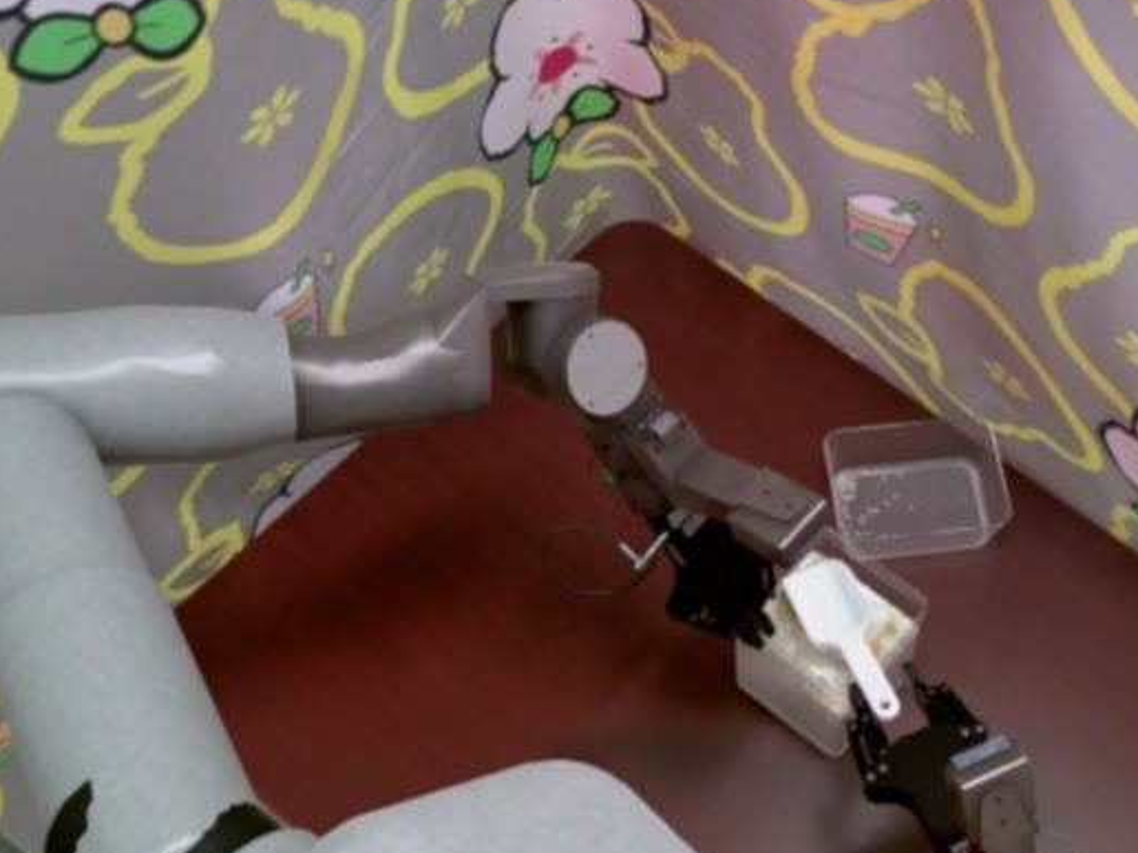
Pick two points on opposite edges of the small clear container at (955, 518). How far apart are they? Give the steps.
Actual size ≈ 14.2 cm
Edges: (833, 497), (1003, 478)
Size in the image = √((1003 − 833)² + (497 − 478)²) = 171 px
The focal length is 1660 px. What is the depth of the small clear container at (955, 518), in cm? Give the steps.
Distance from the camera = focal length × actual size ÷ size in the image = 1660 × 14.2 ÷ 171 = 137.8 cm
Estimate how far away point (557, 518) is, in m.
1.366
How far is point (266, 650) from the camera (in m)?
1.301
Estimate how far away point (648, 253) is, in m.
1.499
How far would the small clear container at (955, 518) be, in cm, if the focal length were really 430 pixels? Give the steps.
Distance from the camera = focal length × actual size ÷ size in the image = 430 × 14.2 ÷ 171 = 35.7 cm
